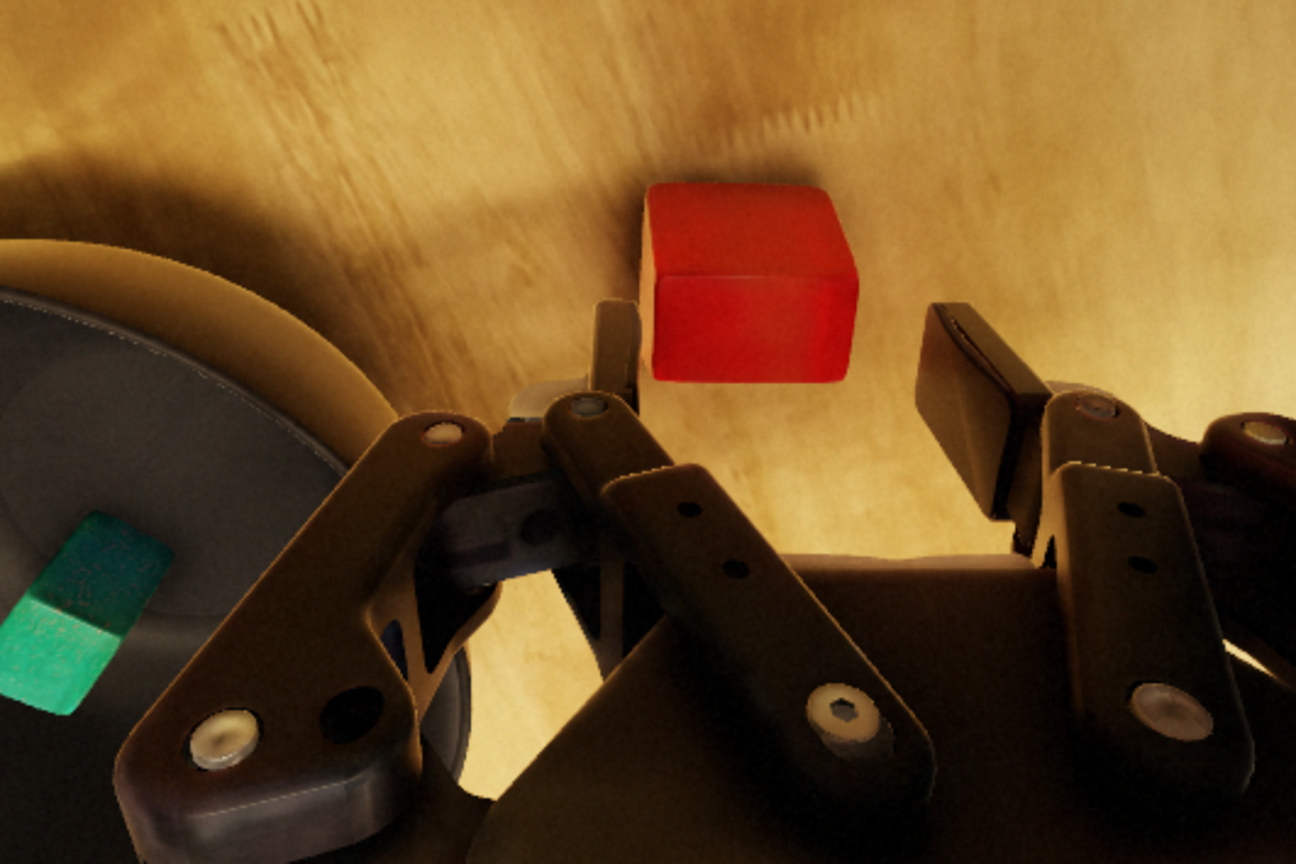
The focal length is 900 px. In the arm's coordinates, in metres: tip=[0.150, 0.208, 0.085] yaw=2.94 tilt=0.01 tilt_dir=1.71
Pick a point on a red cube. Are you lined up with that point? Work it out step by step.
Red cube: at (765, 279)
Going straight down, the gripper lands at: (767, 323)
Error right in the picture ~ -0.001 m
Error up in the picture ~ 0.009 m
Picture right, in the arm's axes = (cos(yaw), sin(yaw)) = (cos(2.94), sin(2.94)) = (-0.980, 0.200)
Picture up, in the arm's axes = (-sin(yaw), cos(yaw)) = (-0.200, -0.980)
Move = error right * picture right + error up * picture up = -0.001 * (-0.980, 0.200) + 0.009 * (-0.200, -0.980) = (-0.001, -0.009) m
New position = tip + move = (0.150, 0.208) + (-0.001, -0.009) = (0.149, 0.199) m
Length of the move = sqrt((-0.001)**2 + (-0.009)**2) = 0.009 m
Lined up (within 0.02 m)? 0.009 < 0.02, so yes
